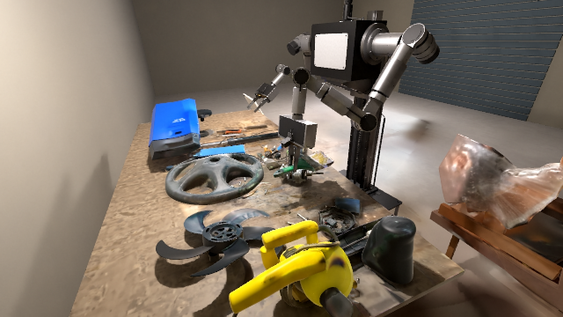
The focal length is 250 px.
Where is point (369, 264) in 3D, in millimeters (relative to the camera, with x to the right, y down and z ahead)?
(228, 273, 636)

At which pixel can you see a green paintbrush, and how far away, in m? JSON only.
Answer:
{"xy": [318, 162], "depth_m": 0.912}

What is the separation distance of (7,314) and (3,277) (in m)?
0.101

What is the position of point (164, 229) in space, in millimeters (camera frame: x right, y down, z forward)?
(-381, 230, 802)

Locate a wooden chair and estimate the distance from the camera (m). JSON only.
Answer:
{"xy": [489, 223], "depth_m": 1.022}

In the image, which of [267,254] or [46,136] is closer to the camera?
[267,254]

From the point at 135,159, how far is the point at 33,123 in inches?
15.86

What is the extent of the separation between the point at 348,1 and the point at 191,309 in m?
1.233

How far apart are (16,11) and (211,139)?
38.01 inches

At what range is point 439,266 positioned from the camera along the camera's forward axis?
0.647 meters

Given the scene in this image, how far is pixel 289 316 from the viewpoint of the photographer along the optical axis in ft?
1.776

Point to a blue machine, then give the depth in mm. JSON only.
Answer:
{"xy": [174, 139], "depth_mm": 1156}

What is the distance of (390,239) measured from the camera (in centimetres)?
57.3

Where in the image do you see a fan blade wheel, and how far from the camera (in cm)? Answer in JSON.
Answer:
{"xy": [234, 226], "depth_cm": 74.2}

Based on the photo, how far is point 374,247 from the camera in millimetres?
611

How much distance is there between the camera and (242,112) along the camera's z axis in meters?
2.049

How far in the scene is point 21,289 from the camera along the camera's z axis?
0.755 metres

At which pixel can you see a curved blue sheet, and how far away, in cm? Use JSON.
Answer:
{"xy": [354, 203], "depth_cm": 86.7}

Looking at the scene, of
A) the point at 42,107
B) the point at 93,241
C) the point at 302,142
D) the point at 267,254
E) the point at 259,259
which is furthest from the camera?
the point at 93,241

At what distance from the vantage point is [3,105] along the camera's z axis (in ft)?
2.759

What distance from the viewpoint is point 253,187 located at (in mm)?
1002

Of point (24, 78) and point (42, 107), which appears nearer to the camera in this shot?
point (24, 78)
